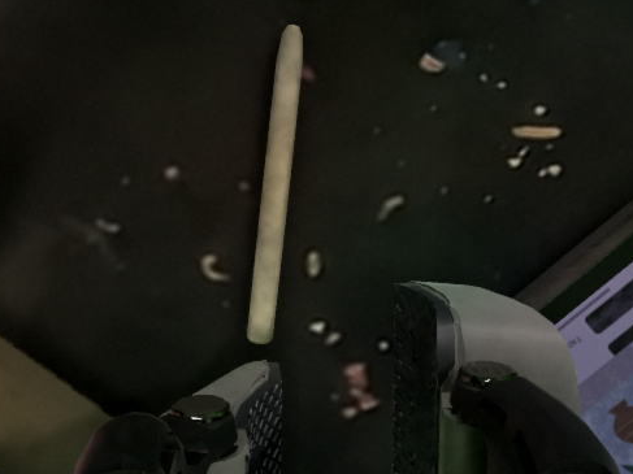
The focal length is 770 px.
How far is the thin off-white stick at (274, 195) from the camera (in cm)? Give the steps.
True size ≈ 7.2 cm
Opposite edges: (258, 344), (293, 24)
Apparent size = √((293 − 258)² + (344 − 24)²) = 322 px
Distance = focal length × true size ÷ apparent size = 770 × 7.2 ÷ 322 = 17.2 cm
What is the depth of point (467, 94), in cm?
17.4
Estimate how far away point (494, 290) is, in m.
0.181
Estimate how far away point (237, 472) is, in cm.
10.3
